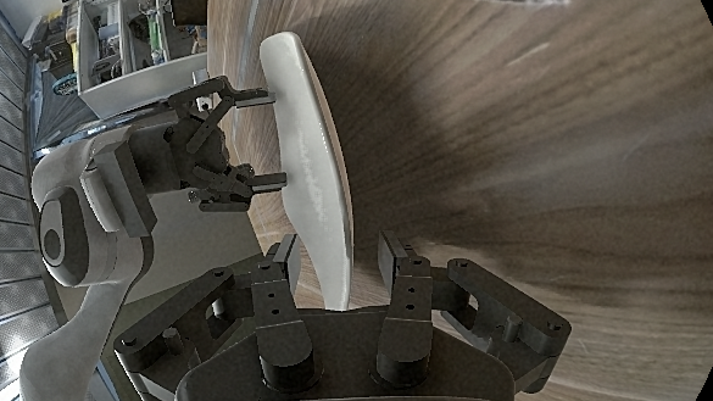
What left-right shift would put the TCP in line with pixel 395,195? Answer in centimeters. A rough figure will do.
Maybe 3 cm to the right.
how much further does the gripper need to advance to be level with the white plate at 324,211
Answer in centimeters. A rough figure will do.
Roughly 8 cm ahead of the tips.
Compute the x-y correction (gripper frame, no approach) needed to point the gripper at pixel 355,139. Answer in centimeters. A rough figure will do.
To center pixel 355,139 on the tool axis, the gripper moves 1 cm to the right and 6 cm up.
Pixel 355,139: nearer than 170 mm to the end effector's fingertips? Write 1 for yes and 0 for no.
1
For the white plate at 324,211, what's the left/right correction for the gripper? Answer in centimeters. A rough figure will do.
1 cm to the left to line up with the white plate at 324,211.
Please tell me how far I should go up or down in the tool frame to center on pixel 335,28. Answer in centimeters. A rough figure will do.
The up/down offset of pixel 335,28 from the tool axis, in the tool frame, is 13 cm up.
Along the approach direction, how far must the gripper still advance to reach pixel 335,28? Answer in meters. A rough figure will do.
0.04 m from the fingertips.
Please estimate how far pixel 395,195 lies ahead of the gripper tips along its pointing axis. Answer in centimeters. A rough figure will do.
Around 3 cm forward.
